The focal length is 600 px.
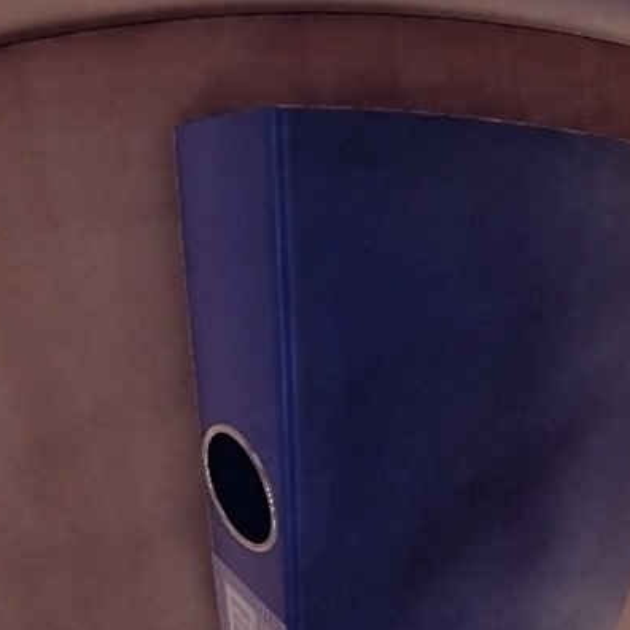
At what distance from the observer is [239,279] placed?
0.363 feet

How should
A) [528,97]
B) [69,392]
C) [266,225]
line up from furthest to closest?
[528,97] > [69,392] > [266,225]

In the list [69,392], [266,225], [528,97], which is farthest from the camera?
[528,97]

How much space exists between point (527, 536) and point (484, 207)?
0.112 m

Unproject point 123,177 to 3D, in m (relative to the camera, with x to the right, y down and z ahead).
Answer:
(-0.039, -0.029, 0.119)

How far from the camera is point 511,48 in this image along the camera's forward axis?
0.600 feet

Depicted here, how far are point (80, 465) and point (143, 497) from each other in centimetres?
1.9

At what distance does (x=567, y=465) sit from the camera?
7.21 inches

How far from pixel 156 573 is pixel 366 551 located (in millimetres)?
56

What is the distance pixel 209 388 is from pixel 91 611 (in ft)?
0.221

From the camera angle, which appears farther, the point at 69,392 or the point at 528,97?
the point at 528,97

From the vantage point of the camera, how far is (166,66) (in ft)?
0.390

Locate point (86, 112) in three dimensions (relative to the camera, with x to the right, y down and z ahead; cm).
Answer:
(-4.4, -4.2, 11.1)

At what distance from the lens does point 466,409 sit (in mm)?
140

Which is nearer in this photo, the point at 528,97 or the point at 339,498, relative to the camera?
the point at 339,498

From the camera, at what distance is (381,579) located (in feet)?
0.447

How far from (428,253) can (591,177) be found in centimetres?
6.9

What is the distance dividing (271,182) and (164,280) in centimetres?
4.3

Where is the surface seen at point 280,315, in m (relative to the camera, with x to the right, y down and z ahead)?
(-0.006, 0.000, 0.103)

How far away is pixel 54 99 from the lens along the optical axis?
107 millimetres

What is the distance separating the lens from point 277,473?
113 millimetres

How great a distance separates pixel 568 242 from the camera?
0.153 m

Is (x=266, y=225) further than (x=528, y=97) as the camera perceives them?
No
